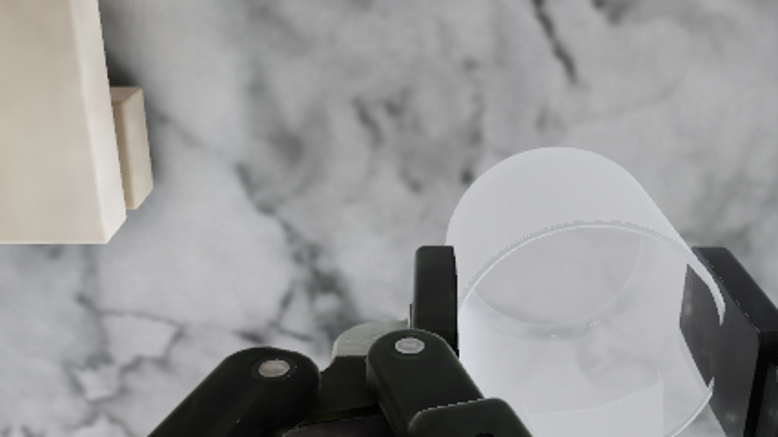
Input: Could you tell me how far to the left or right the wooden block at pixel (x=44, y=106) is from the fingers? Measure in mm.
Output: 102 millimetres left.
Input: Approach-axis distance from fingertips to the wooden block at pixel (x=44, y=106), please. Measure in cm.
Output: Around 2.0 centimetres to go.
